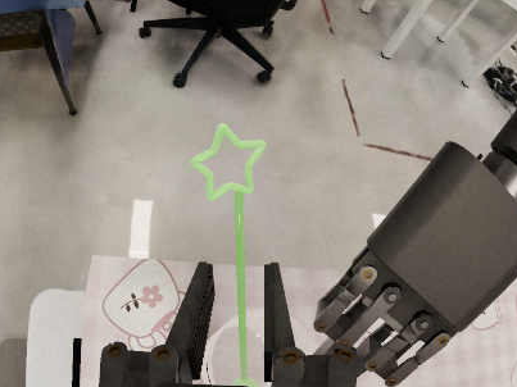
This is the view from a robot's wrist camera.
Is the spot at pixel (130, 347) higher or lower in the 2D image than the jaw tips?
lower
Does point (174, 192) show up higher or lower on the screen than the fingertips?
higher
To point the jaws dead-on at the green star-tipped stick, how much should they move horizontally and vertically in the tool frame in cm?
0 to the left, 4 up
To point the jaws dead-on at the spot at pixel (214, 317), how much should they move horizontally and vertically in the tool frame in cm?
4 to the left, 12 down
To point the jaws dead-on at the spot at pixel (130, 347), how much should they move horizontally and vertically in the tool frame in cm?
11 to the left, 13 down
